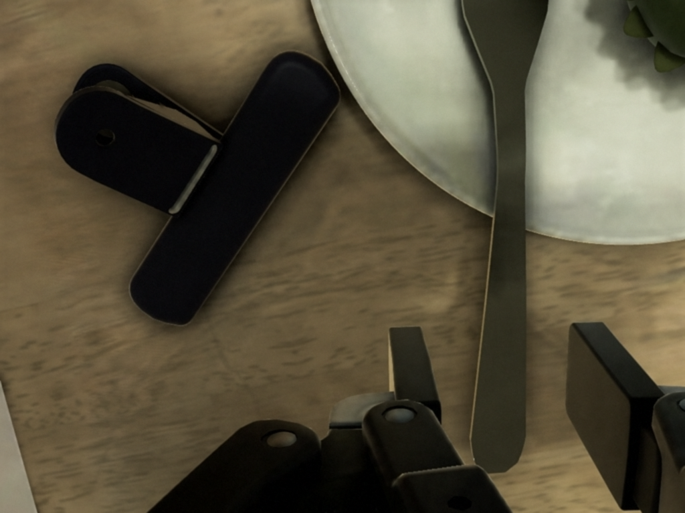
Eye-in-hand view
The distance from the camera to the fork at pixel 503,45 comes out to 20.1 cm.
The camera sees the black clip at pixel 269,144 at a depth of 21.3 cm.
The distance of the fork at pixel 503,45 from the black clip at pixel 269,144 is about 6.6 cm.
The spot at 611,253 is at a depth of 23.1 cm.
